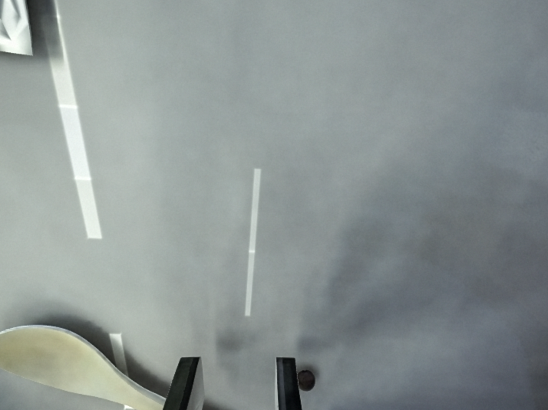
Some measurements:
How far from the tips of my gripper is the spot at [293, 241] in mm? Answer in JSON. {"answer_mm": 55}
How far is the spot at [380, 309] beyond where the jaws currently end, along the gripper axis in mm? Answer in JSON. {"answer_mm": 11}
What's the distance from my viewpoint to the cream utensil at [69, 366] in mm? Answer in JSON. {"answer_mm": 117}
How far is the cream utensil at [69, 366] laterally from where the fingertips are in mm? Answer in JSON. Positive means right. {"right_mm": -72}
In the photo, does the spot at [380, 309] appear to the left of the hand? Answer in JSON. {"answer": false}
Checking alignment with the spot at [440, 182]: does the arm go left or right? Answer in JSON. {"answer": "right"}
